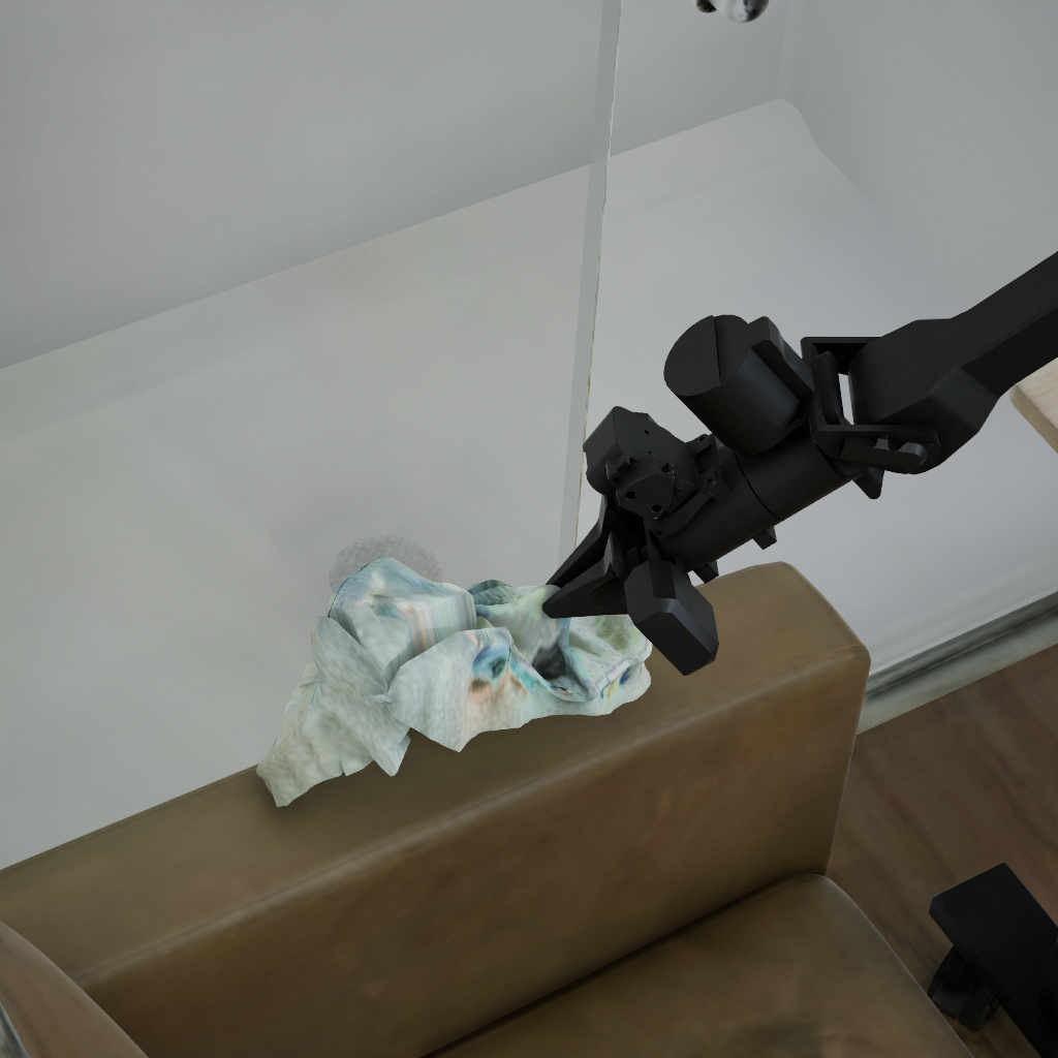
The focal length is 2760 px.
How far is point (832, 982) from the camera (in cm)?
190.7
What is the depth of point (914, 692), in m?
2.690
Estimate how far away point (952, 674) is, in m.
2.707
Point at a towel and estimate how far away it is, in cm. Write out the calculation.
Position in the image: (410, 677)
Edges: (414, 572), (464, 745)
Span in the image = sqrt((464 - 414)^2 + (745 - 572)^2) = 180 px
Physical span: about 10.7 cm
Distance from the camera = focal length * physical span / span in the image = 2760 * 10.7 / 180 = 164.1 cm
